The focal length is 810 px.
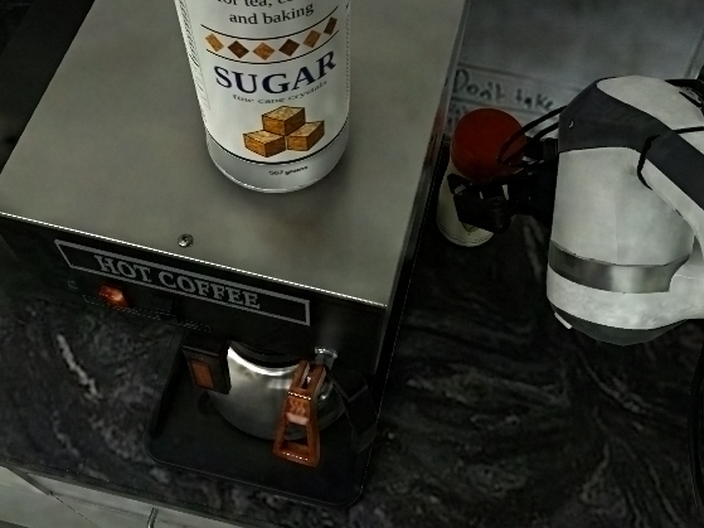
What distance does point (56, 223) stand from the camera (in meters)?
0.429

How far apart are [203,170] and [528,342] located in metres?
0.537

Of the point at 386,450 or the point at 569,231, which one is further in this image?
the point at 386,450

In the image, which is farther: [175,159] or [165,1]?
[165,1]

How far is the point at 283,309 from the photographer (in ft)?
1.453

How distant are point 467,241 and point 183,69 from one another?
20.04 inches

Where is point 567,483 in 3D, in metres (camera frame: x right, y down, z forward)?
(0.219, 0.223, 0.816)

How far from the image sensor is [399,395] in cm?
85.4

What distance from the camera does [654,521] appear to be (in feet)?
2.625

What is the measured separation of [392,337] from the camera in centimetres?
83.7

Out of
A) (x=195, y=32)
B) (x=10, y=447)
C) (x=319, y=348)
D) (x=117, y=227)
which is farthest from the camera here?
(x=10, y=447)

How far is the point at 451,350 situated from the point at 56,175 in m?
0.532

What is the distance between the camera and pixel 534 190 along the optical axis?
2.347 ft

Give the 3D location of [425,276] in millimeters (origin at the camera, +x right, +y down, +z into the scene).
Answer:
(84, 14, 920)

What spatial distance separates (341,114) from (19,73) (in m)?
0.766

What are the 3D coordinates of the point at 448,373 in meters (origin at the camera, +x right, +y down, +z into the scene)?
(0.105, 0.118, 0.867)

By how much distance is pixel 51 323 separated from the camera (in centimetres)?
88.2

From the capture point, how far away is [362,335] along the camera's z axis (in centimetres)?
45.5

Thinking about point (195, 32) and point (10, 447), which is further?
point (10, 447)

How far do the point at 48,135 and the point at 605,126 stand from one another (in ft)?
1.077

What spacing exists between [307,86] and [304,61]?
18mm

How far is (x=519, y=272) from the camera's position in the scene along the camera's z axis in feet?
3.035

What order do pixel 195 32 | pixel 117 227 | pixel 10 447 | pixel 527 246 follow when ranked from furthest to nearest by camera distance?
pixel 527 246 > pixel 10 447 > pixel 117 227 > pixel 195 32
